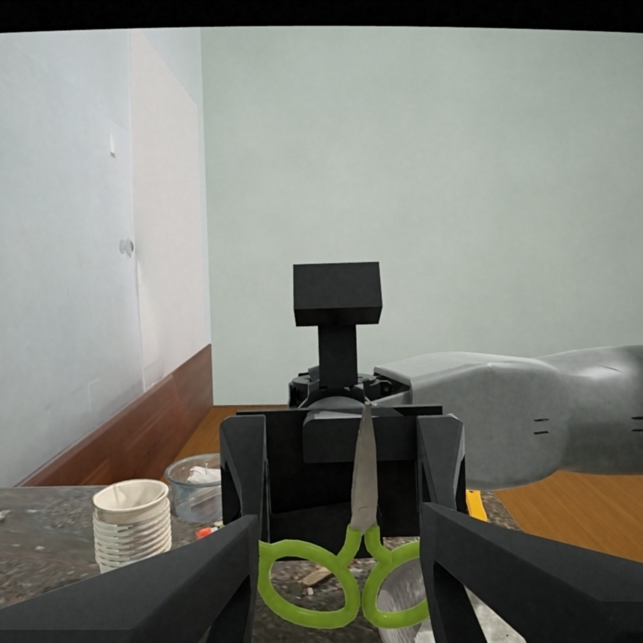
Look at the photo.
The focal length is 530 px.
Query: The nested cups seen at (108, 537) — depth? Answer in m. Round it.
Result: 0.41
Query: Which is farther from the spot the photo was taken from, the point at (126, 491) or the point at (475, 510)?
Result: point at (475, 510)
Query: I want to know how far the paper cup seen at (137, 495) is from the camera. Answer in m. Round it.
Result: 0.46
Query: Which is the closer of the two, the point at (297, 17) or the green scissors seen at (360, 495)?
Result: point at (297, 17)
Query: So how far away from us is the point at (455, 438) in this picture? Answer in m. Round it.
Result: 0.22
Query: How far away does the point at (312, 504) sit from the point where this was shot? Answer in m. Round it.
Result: 0.26
